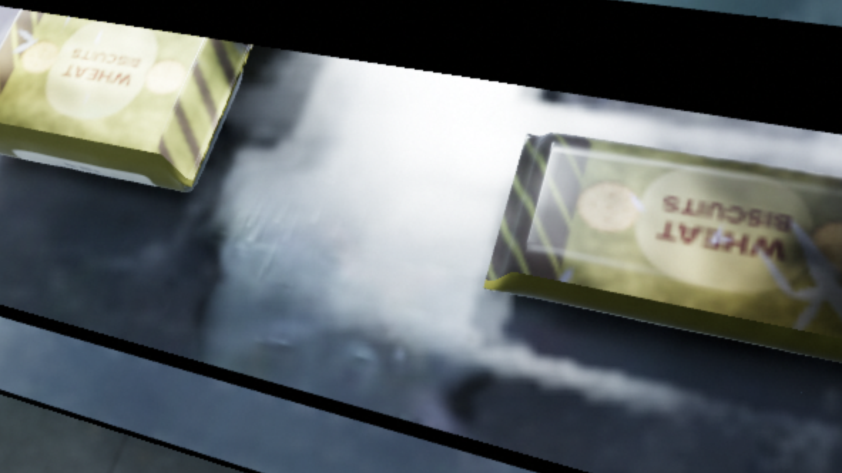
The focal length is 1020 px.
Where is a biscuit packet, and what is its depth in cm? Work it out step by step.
Position in the image: (747, 242)
Edge pixels: (677, 328), (713, 156)
Apparent size = √((713 − 677)² + (328 − 156)²) = 176 px
Physical size ≈ 9.8 cm
Distance = focal length × physical size ÷ apparent size = 1020 × 9.8 ÷ 176 = 56.8 cm
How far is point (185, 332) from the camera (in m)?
0.628
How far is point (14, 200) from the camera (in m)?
0.709
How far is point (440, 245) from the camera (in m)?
0.615
